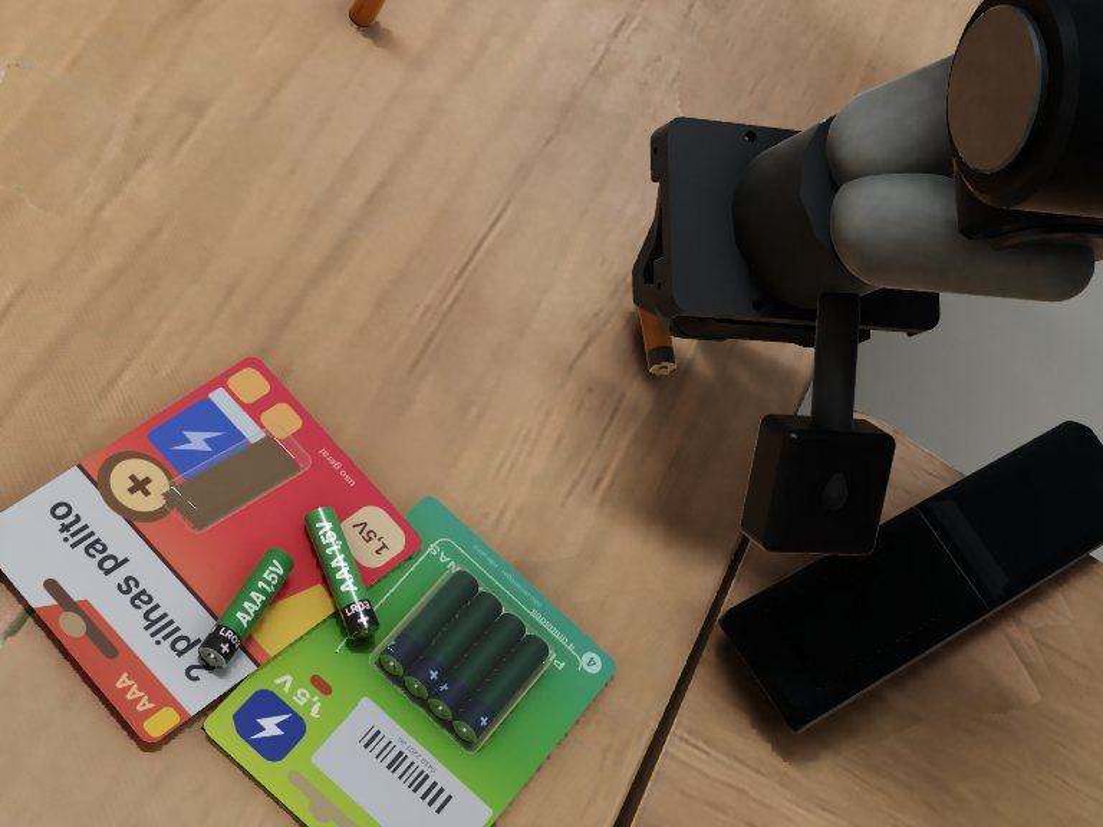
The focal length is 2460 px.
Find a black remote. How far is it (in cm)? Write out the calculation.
Position in the image: (1064, 520)
Edges: (900, 513), (970, 627)
Span in the image = √((970 − 900)² + (627 − 513)²) = 134 px
True span ≈ 4.9 cm
Distance from the camera = focal length × true span ÷ span in the image = 2460 × 4.9 ÷ 134 = 90.0 cm
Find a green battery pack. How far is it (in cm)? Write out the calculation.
Position in the image: (487, 672)
Edges: (324, 618), (515, 793)
Span in the image = √((515 − 324)² + (793 − 618)²) = 259 px
True span ≈ 8.3 cm
Distance from the camera = focal length × true span ÷ span in the image = 2460 × 8.3 ÷ 259 = 78.8 cm
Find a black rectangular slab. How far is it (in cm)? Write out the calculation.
Position in the image: (889, 603)
Edges: (830, 575), (877, 653)
Span in the image = √((877 − 830)² + (653 − 575)²) = 91 px
True span ≈ 3.2 cm
Distance from the camera = focal length × true span ÷ span in the image = 2460 × 3.2 ÷ 91 = 86.5 cm
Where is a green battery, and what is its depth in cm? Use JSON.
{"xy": [227, 646], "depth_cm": 75.5}
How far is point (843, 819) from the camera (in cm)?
84.5
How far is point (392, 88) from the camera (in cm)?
91.4
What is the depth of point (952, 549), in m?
0.91
